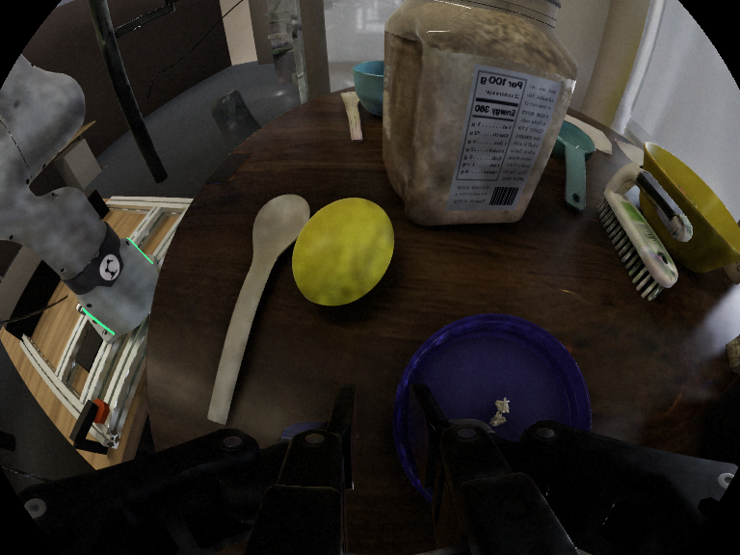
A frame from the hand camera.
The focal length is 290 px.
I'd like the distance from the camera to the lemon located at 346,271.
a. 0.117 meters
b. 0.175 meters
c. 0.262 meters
a
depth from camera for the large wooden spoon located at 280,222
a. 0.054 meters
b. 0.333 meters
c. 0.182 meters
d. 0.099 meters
c
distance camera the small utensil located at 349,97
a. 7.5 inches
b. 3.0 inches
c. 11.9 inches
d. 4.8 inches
c
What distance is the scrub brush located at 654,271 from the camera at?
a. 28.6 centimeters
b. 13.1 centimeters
b
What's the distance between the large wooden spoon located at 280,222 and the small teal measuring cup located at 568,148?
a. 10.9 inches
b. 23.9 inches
a
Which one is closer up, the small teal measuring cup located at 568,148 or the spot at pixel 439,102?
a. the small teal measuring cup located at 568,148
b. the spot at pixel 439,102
b
